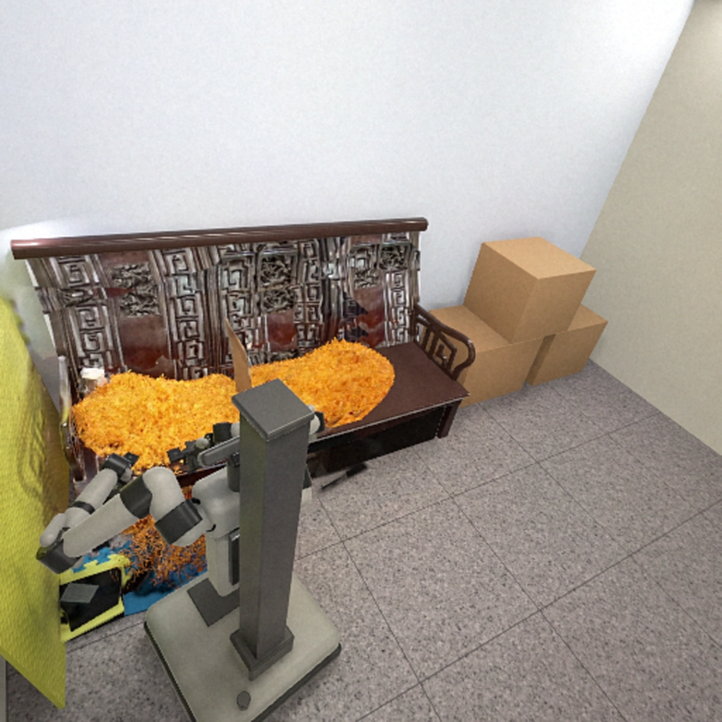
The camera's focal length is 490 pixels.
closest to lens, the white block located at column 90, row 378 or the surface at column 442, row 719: the surface at column 442, row 719
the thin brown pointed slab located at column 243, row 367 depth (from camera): 1.98 meters
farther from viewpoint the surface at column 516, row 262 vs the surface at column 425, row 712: the surface at column 516, row 262
